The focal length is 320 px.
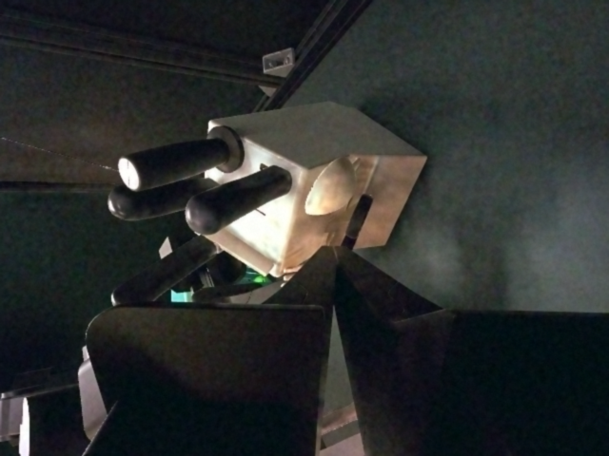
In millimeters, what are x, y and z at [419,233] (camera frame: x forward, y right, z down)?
(217, 78, 4)

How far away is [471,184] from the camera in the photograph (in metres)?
0.181

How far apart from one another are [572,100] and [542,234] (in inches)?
2.35

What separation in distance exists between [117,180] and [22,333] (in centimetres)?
41.9

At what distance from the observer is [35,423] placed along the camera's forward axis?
19.1 centimetres

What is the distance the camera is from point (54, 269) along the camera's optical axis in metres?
0.745

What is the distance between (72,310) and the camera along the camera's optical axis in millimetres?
795

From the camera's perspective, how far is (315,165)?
0.491ft

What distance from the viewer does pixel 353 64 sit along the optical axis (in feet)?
0.905

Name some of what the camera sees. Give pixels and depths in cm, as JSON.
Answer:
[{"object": "black handled knife", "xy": [171, 272], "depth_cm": 16.1}, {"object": "sharpening steel", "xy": [228, 150], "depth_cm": 15.7}]

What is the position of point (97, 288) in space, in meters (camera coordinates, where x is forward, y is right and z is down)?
(0.791, -0.516, 0.151)

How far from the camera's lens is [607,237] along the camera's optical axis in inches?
5.07

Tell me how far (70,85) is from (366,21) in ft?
1.128

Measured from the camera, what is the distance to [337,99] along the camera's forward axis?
0.987 ft

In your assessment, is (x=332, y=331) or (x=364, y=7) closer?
(x=364, y=7)

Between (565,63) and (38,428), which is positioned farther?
(38,428)

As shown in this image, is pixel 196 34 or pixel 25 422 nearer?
pixel 25 422

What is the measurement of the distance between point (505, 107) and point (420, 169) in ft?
0.186
